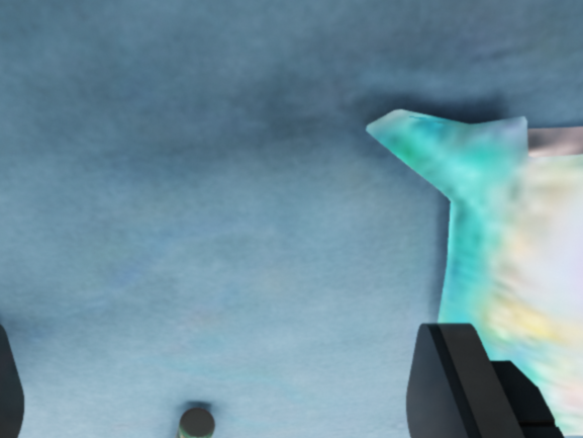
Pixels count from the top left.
what depth is the spot at x=458, y=402 at
Roughly 76 mm.
What distance is the spot at x=118, y=372 from the camera at?
Roughly 203 mm.
How far off is the spot at x=316, y=234 from whoever took this picture?
Roughly 157 mm.
how far away is the spot at x=457, y=17 from the camera in this shot
Roughly 114 mm.
Can you estimate how far the spot at x=458, y=402 is from the spot at x=523, y=57?
Roughly 76 mm.
Which is at a greater distance from the camera, the spot at x=226, y=328 or the spot at x=96, y=411?
The spot at x=96, y=411.
Give me the range from the camera to the spot at x=523, y=57.
Roughly 122 mm.
From the spot at x=316, y=234, how far is the spot at x=226, y=328?
Roughly 50 mm.
